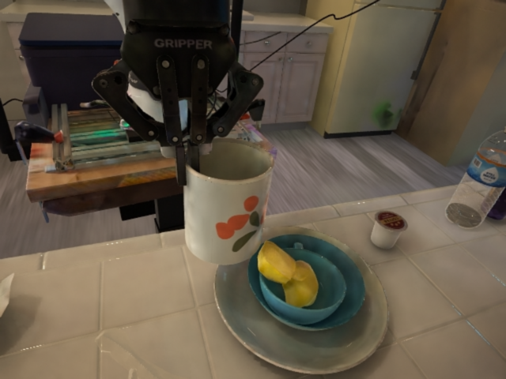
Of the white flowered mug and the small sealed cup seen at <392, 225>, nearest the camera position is the white flowered mug.
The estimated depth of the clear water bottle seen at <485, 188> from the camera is 0.530 meters.
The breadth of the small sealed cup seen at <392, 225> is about 0.046 meters.
